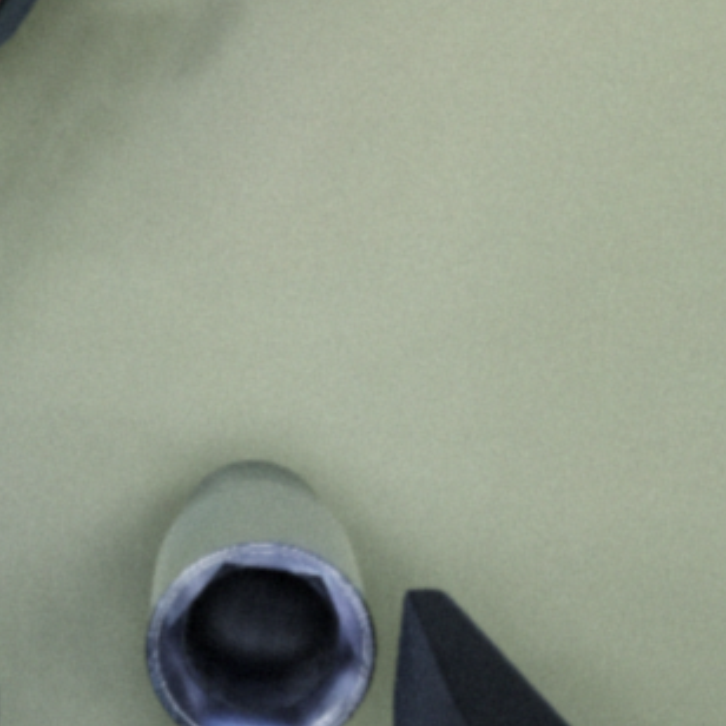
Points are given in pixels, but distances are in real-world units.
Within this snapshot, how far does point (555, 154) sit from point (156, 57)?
38mm

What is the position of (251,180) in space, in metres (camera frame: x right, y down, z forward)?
(-0.010, -0.017, 0.104)

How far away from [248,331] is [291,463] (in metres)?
0.014

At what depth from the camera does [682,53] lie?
10.6 cm

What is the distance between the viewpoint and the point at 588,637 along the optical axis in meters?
0.118

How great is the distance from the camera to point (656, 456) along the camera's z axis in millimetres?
115

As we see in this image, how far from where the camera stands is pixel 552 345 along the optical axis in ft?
0.365

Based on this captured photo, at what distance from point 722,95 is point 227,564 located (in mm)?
62

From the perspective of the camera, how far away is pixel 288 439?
4.34 inches

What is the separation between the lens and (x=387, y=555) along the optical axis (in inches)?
4.49

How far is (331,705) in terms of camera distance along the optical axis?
8.9 cm

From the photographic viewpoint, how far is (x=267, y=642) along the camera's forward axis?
3.78 inches

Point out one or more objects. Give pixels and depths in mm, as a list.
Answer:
- short silver socket (248, 618): 95 mm

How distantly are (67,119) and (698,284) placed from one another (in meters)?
0.061

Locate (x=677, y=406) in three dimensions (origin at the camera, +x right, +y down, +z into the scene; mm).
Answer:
(30, 4, 114)
